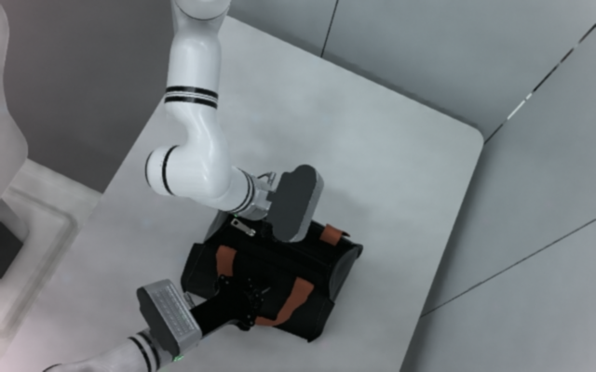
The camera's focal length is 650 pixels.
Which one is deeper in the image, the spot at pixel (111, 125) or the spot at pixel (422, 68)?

the spot at pixel (111, 125)

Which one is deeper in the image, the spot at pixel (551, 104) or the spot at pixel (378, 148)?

the spot at pixel (378, 148)

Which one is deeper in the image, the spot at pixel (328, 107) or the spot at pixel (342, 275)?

the spot at pixel (328, 107)

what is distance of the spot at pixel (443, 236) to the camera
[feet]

4.0 feet

